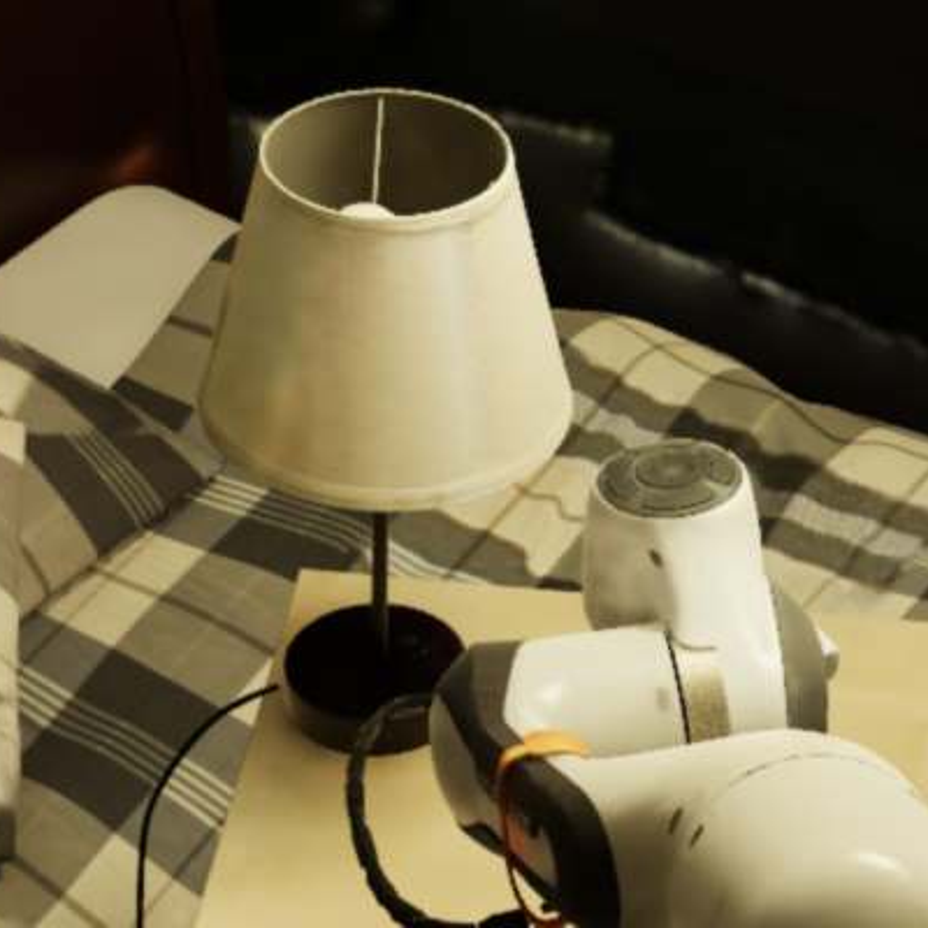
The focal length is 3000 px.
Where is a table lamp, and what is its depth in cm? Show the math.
Position in the image: (342, 365)
Opposite edges: (220, 453), (565, 369)
Apparent span = √((565 − 220)² + (453 − 369)²) = 355 px
Real span ≈ 20.9 cm
Distance = focal length × real span ÷ apparent span = 3000 × 20.9 ÷ 355 = 176.6 cm
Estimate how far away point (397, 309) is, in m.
1.676
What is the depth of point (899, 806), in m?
1.092
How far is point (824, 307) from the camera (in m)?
3.484
